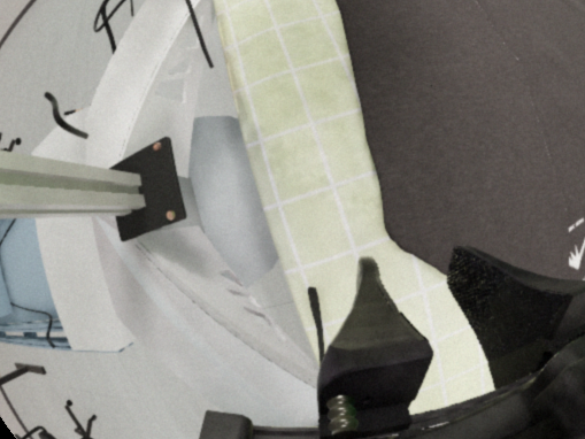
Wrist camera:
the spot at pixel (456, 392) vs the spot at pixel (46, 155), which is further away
spot at pixel (46, 155)
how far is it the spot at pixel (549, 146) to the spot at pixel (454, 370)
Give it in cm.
21.3
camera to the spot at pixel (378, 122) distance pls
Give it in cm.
16.7
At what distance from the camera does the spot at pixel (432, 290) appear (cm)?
17.1
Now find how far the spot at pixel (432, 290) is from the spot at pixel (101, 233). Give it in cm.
31.4
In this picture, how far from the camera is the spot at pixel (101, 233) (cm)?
23.3
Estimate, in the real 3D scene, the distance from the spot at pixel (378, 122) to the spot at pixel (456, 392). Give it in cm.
24.1
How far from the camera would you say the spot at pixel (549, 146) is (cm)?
14.3
